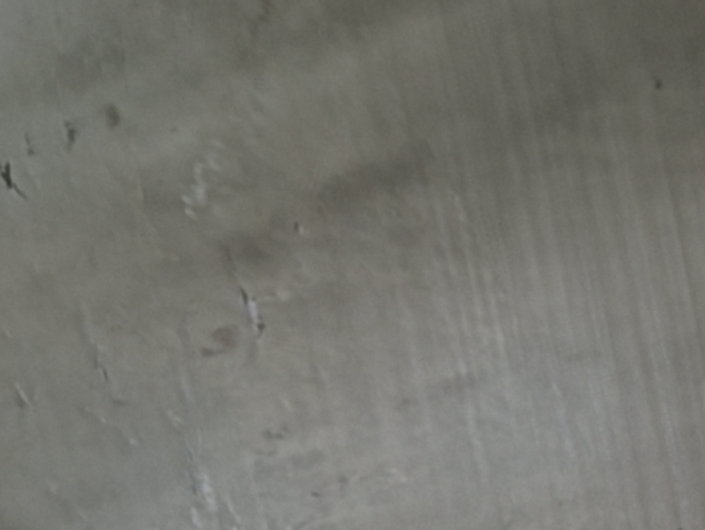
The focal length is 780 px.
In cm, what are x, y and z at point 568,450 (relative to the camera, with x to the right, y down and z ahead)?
(6.0, 5.1, 21.8)

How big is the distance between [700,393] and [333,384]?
10.0cm

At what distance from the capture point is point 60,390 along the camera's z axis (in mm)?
227

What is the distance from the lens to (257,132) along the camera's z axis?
0.703ft

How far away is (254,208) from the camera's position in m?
0.217

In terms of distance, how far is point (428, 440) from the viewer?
22.0cm

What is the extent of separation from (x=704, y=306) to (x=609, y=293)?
0.98 inches

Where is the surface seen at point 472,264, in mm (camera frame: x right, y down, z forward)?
(33, 0, 214)

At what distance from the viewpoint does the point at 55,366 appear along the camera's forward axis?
0.742 ft

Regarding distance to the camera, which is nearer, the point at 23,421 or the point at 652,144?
the point at 652,144

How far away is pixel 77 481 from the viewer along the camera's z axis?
0.229 metres

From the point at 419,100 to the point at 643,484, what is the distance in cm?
12.1

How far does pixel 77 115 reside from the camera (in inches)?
8.56

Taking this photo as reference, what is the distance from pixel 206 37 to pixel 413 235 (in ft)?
0.254

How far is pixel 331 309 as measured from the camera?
0.218 metres

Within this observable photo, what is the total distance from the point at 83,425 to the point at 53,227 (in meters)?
0.058

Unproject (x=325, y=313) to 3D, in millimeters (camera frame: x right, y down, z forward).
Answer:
(-8, 14, 218)

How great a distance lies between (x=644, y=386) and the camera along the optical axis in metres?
0.214

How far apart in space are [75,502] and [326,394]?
8.2cm
